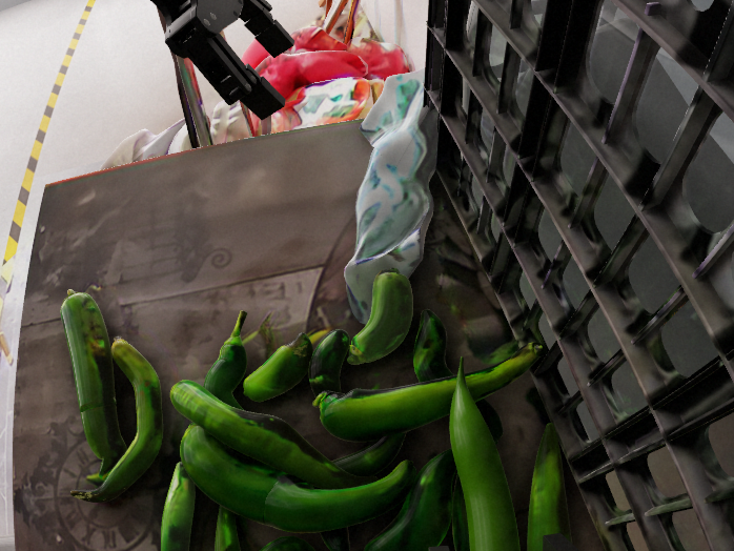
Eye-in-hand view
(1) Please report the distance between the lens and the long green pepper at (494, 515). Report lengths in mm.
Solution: 226 mm
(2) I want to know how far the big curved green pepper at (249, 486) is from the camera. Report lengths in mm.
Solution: 242 mm
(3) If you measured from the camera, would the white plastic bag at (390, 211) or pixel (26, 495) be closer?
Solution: pixel (26, 495)
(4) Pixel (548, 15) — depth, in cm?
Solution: 16.8 cm
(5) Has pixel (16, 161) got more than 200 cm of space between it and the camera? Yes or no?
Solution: no
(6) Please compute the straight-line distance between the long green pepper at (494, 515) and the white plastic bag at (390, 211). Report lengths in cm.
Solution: 21.4 cm
